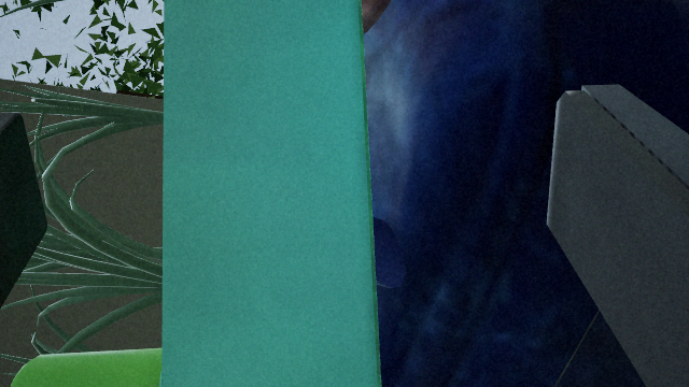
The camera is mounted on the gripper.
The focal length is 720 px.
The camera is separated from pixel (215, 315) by 0.079 m.
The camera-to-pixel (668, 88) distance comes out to 0.231 m.
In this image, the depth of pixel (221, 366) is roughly 0.078 m.
